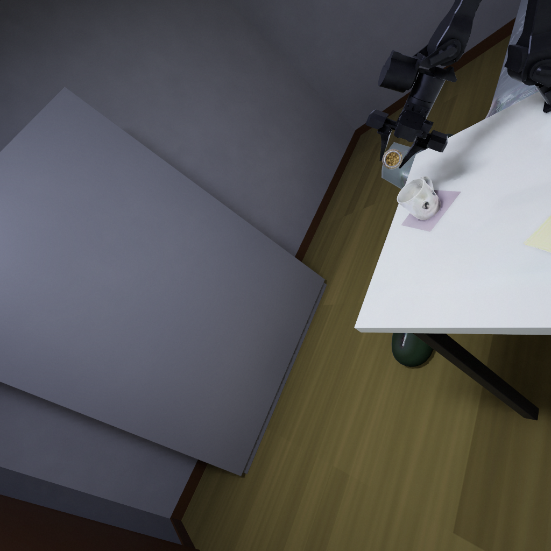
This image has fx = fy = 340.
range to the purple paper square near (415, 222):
0.9 m
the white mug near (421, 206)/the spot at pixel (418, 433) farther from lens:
the spot at pixel (418, 433)
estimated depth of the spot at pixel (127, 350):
1.8 m
